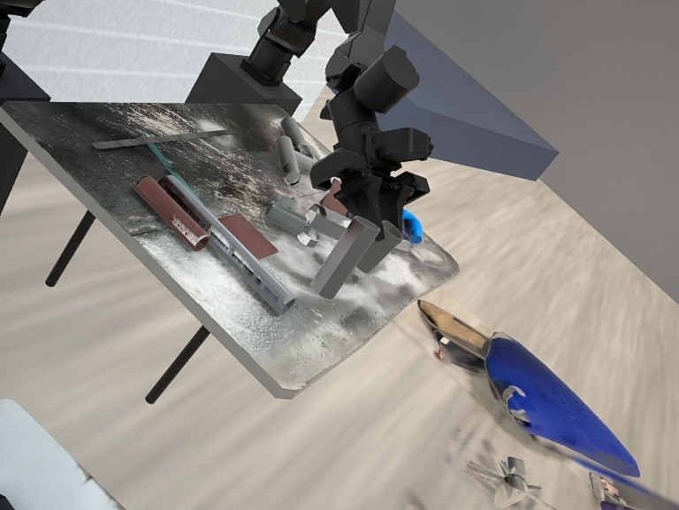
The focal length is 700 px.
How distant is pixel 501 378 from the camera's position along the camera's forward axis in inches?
52.21

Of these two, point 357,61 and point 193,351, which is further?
point 357,61

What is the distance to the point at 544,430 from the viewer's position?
133.9cm

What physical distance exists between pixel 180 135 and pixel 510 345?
2.733 ft

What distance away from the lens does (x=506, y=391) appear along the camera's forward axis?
1310 mm

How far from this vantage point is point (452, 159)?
265.1cm

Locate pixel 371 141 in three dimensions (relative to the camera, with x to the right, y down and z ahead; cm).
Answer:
(4.0, -14.0, 86.2)

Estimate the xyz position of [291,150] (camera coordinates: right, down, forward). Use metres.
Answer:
(-0.072, -0.157, 1.048)

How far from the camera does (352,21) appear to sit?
605 mm

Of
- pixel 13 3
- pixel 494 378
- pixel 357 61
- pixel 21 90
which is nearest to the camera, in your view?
pixel 13 3

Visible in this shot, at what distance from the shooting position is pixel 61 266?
0.91 metres

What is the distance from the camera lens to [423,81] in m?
2.65

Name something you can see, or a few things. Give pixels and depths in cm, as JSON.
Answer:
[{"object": "blue bag", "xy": [512, 377], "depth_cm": 134.0}, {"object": "reddish-brown hollow cylinder", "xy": [150, 186], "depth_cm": 74.9}, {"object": "long grey pipe", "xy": [278, 303], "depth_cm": 72.3}]

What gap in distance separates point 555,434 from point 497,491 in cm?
27.6

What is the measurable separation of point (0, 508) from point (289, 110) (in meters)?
1.06

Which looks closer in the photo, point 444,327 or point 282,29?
point 282,29

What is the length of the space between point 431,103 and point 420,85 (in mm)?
161

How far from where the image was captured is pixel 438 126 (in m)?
2.43
